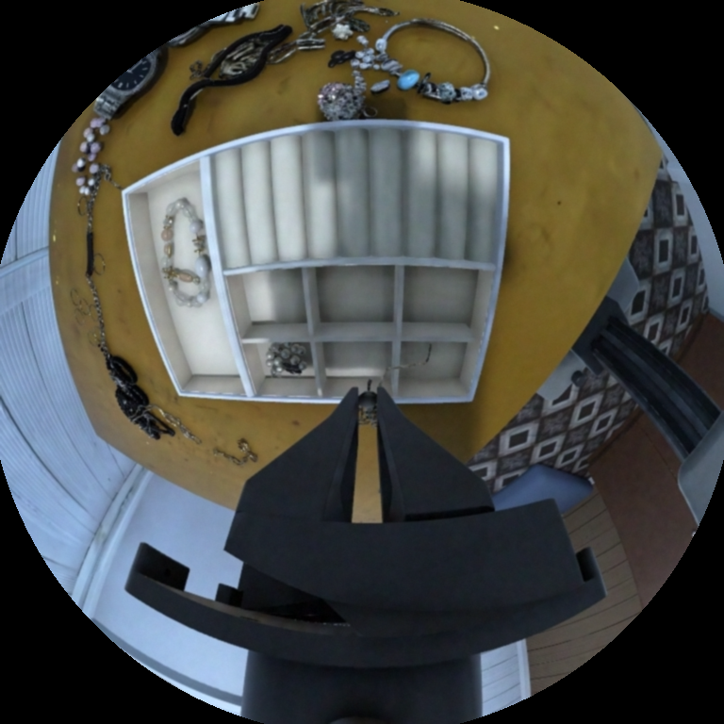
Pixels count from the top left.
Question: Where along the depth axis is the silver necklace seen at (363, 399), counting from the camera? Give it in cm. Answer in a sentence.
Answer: Seen from the camera, the silver necklace seen at (363, 399) lies at a depth of 11.6cm.

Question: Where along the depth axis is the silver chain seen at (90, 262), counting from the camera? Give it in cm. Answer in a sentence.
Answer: Seen from the camera, the silver chain seen at (90, 262) lies at a depth of 12.3cm.

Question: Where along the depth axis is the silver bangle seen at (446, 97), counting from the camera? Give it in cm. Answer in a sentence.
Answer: Seen from the camera, the silver bangle seen at (446, 97) lies at a depth of 7.5cm.

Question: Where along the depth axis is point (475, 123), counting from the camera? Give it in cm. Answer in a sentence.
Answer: Seen from the camera, point (475, 123) lies at a depth of 8.7cm.

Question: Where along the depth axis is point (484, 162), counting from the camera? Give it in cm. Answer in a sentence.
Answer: Seen from the camera, point (484, 162) lies at a depth of 8.5cm.

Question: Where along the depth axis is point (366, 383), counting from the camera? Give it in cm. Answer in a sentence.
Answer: Seen from the camera, point (366, 383) lies at a depth of 17.1cm.

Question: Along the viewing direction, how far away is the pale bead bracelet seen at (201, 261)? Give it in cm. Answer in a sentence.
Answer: From the look of it, the pale bead bracelet seen at (201, 261) is 12.5cm from the camera.

